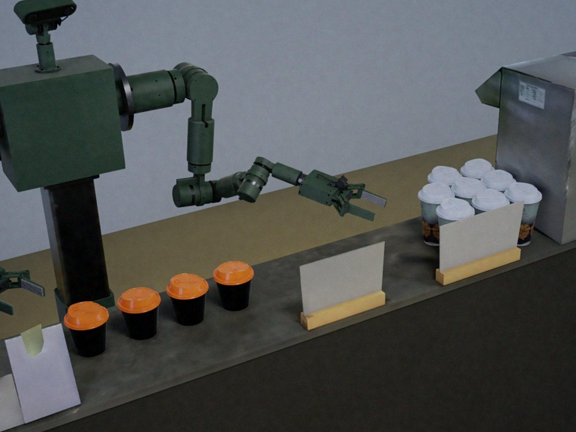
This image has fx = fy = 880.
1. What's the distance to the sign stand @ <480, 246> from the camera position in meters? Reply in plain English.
Roughly 2.14 meters from the viewpoint.
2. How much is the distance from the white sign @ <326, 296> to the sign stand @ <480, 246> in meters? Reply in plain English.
It comes to 0.44 meters.
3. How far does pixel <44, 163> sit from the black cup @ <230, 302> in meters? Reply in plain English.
Somewhere around 0.67 meters.
